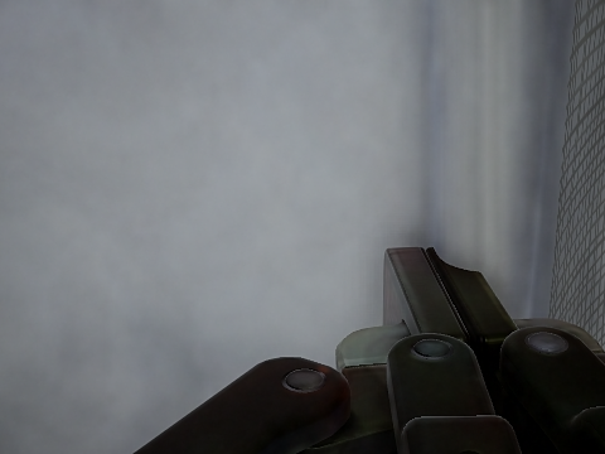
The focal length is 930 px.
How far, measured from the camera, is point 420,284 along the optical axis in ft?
0.50

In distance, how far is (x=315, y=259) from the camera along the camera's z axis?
0.18 meters

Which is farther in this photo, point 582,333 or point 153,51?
point 153,51

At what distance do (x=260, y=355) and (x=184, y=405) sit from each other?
2.6cm

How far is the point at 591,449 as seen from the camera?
0.334ft

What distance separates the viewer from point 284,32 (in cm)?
17.2

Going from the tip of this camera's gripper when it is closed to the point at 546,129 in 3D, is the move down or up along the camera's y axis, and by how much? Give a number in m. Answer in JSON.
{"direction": "up", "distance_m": 0.030}

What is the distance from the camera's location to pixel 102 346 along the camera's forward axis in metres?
0.22

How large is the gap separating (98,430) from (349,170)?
0.10 meters

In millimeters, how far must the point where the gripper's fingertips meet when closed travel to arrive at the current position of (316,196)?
28

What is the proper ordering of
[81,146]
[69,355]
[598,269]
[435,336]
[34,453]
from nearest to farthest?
[435,336] < [81,146] < [69,355] < [34,453] < [598,269]

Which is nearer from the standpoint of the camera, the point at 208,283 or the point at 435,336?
the point at 435,336

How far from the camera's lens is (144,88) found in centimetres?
19.2

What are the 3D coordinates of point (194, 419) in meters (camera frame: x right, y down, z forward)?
(-0.013, 0.023, 0.111)

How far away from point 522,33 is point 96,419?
5.68 inches

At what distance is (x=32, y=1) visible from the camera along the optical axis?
20.1 cm

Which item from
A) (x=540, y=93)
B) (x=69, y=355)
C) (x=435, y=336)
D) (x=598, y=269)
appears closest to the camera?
(x=435, y=336)

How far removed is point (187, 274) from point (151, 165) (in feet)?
0.08

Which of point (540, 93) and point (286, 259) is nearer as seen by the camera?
point (540, 93)

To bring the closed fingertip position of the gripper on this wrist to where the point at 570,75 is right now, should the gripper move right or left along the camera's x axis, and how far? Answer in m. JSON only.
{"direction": "right", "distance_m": 0.035}

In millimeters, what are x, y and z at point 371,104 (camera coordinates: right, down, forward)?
(12, -22, 167)

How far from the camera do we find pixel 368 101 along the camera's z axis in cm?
16.7

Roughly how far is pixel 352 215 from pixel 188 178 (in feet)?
0.12

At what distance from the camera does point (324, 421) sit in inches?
4.49

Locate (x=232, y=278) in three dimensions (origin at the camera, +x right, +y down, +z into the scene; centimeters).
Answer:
(-1.5, 1.1, 19.4)

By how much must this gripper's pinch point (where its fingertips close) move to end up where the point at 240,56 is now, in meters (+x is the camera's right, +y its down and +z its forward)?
(-0.034, -0.045, 0.007)
